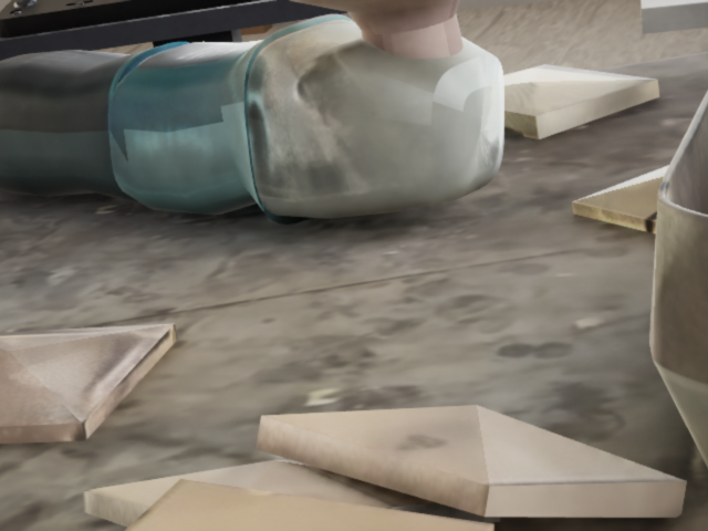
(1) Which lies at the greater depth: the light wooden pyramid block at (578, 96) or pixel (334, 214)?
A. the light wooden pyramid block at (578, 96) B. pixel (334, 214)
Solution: A
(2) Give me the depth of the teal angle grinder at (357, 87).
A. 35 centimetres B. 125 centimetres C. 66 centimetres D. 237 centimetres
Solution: C
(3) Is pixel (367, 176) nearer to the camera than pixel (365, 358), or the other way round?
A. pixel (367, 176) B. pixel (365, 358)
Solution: B
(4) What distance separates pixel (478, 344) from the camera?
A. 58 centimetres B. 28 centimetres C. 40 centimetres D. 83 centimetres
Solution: A
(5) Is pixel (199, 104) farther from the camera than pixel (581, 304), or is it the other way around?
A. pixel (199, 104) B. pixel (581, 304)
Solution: A
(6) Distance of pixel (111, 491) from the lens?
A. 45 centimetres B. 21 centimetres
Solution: A
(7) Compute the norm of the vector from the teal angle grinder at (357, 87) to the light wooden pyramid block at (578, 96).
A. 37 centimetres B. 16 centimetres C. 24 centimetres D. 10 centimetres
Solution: B
